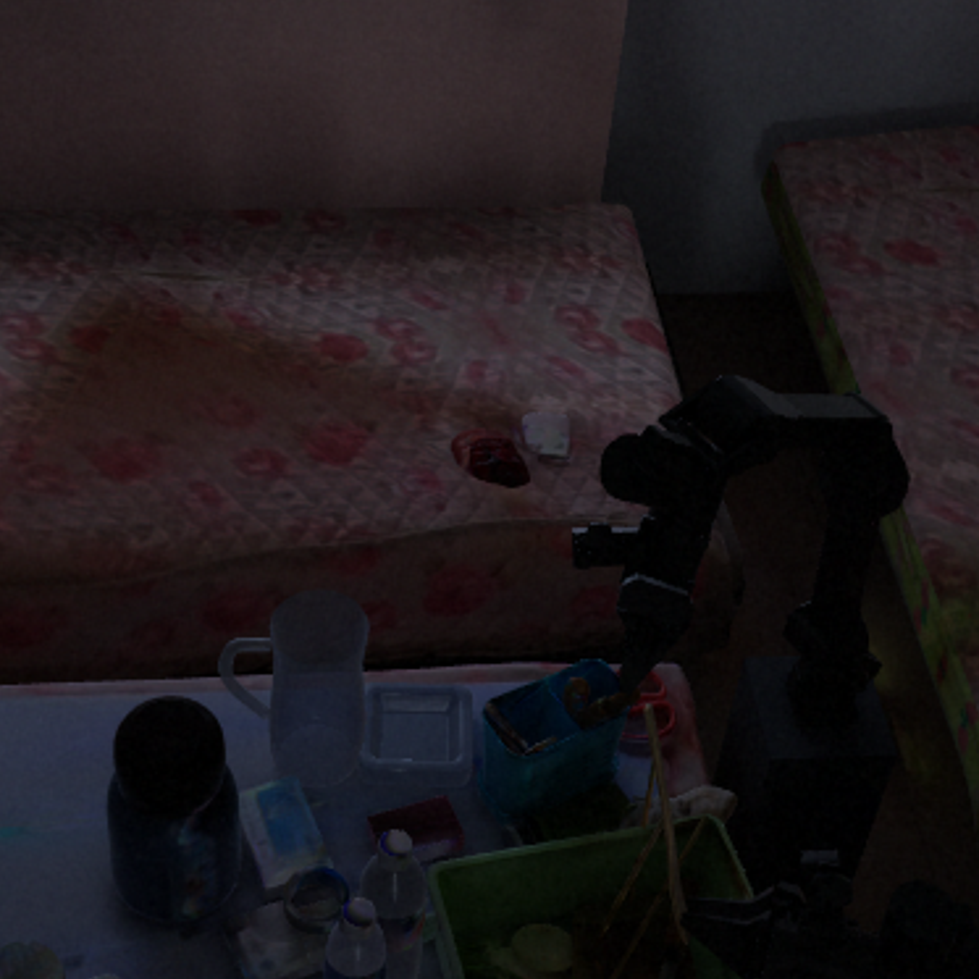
### How wide should I open the fingers to get around the big flask @ (161, 799), in cm?
Roughly 13 centimeters.

### Of the two, the square shallow dish @ (421, 751) and the big flask @ (161, 799), which is closest to the camera?
The big flask.

### distance from camera to the translucent water jug @ (337, 636), in cm?
Roughly 199 centimeters.

